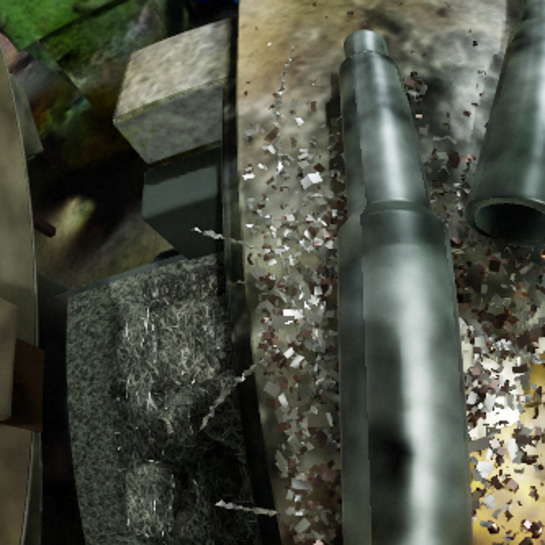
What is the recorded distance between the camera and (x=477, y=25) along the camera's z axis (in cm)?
14.1

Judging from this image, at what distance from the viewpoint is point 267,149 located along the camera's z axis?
13.5 centimetres

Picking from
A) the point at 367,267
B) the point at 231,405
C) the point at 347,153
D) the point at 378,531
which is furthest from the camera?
the point at 231,405

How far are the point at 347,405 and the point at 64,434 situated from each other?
44.1cm

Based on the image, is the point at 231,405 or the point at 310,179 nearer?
the point at 310,179

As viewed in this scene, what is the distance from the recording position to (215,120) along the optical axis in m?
0.249

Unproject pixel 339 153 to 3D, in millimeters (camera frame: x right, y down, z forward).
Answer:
(19, -38, 127)

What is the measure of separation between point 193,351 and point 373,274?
210 mm

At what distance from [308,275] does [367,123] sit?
0.043m

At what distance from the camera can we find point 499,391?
8.7 centimetres

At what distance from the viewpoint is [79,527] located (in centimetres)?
36.7

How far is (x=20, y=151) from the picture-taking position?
118 millimetres

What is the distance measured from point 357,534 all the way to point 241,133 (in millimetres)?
125

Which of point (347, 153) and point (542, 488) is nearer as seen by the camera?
point (542, 488)

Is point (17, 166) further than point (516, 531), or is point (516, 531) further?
point (17, 166)

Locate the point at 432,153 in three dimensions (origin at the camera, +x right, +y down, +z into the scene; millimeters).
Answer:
(45, -37, 116)

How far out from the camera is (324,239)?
4.55 inches

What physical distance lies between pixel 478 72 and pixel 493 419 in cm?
11.9

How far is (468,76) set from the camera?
0.130 metres

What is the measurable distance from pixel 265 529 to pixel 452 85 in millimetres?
173

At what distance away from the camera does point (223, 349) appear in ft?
0.856

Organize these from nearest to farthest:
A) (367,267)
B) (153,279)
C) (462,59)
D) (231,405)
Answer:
1. (367,267)
2. (462,59)
3. (231,405)
4. (153,279)

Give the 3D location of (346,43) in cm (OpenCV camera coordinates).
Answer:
(1.9, -7.6, 12.4)
